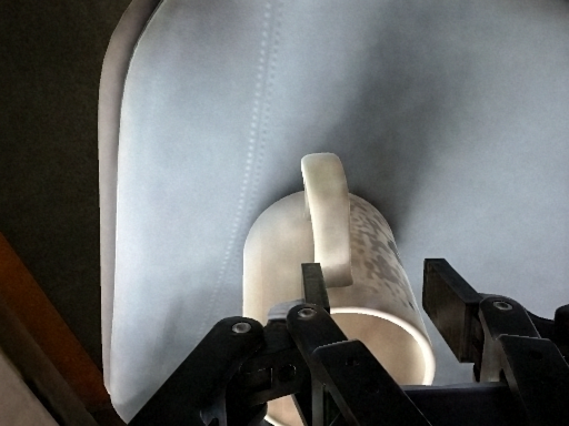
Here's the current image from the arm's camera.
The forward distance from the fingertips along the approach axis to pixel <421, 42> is 8.7 cm.
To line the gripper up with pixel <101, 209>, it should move 13.8 cm to the left and 0.7 cm up.
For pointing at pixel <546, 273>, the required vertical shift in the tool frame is down.
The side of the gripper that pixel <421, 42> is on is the right.
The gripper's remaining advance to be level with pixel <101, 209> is 8.5 cm.
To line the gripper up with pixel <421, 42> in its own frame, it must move 9.8 cm up.
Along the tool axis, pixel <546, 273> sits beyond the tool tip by 10.0 cm.
